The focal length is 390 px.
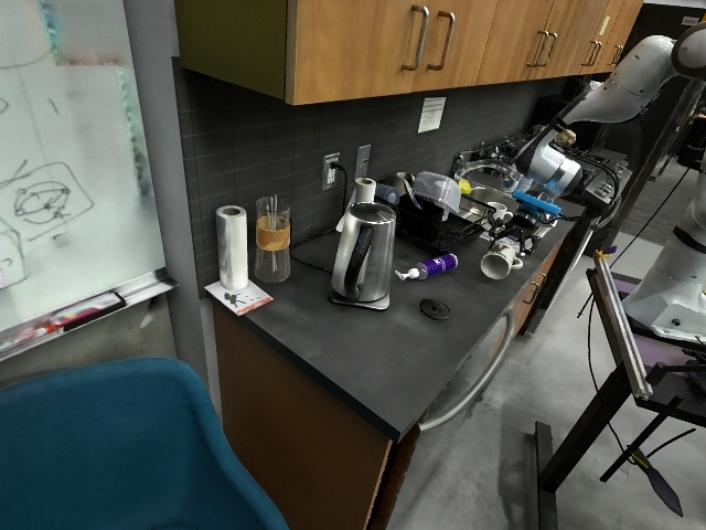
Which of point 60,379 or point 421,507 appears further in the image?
point 421,507

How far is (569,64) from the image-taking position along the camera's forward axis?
1751mm

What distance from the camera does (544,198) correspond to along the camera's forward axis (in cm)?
117.0

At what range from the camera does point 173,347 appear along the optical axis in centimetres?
124.7

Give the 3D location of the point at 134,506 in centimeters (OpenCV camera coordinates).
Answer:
(-53.2, 58.5, 95.1)

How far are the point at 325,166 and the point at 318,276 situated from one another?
0.338 metres

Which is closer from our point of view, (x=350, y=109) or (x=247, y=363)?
(x=247, y=363)

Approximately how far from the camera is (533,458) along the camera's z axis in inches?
65.97

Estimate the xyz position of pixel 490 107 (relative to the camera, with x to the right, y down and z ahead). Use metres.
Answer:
(0.711, -0.814, 2.027)

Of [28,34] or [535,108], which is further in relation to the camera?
[535,108]

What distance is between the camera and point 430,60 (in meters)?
0.840

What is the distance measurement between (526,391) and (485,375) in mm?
1212

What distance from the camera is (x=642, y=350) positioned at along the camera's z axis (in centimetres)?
96.2

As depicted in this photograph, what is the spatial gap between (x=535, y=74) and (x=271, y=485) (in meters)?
1.692

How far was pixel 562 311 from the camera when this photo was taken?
261.1 centimetres

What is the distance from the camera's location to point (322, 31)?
573 millimetres

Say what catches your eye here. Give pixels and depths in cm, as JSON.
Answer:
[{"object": "translucent plastic container", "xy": [449, 187], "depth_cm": 131.6}, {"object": "silver electric kettle", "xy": [373, 262], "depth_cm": 94.4}, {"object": "cutlery holder", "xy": [431, 210], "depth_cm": 125.0}, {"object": "cabinet door", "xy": [506, 65], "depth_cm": 118.5}, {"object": "white mug", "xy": [489, 265], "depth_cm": 118.2}]

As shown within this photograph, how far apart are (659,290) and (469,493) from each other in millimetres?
1028
